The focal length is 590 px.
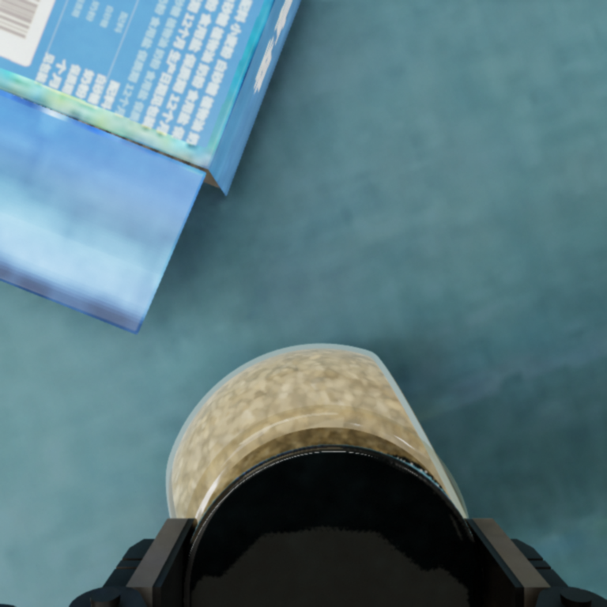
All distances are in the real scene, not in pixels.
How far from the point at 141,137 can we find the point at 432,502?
0.134 m

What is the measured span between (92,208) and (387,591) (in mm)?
135

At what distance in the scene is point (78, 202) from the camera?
182 mm

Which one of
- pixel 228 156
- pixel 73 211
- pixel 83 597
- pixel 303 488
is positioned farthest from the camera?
pixel 228 156

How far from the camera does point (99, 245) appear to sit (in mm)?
182

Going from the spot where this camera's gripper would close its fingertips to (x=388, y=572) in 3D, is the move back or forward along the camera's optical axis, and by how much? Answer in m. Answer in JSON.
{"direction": "back", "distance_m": 0.018}

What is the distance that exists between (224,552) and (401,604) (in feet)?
0.132

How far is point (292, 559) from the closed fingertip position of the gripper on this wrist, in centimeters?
2.1

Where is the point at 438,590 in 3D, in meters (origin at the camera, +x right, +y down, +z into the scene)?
(0.029, 0.062, 0.128)

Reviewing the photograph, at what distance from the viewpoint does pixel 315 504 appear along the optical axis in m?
0.128

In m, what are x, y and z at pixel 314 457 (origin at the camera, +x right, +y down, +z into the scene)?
(0.002, 0.033, 0.127)

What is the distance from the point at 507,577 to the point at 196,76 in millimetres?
158

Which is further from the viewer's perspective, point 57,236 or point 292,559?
point 57,236

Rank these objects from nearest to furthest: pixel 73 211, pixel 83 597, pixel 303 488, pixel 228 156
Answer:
pixel 83 597 → pixel 303 488 → pixel 73 211 → pixel 228 156

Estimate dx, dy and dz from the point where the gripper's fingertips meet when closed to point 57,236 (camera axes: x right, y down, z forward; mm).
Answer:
(-82, -83, 36)

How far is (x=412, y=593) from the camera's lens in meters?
0.128

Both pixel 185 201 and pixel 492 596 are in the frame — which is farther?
pixel 185 201

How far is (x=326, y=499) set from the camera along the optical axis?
12.8 centimetres

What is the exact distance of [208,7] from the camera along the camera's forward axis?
182 millimetres

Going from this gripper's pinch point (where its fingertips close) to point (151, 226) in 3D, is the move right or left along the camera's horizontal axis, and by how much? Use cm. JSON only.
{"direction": "left", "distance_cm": 5.3}

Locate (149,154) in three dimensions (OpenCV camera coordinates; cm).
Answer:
(-4.7, -4.6, 18.2)

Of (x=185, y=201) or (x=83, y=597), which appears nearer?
(x=83, y=597)

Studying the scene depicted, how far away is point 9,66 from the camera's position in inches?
7.16

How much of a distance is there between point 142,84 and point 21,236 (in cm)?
6.0

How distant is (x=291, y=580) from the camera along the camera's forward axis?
0.128m

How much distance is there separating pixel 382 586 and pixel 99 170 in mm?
140

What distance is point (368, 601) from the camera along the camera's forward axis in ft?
0.422
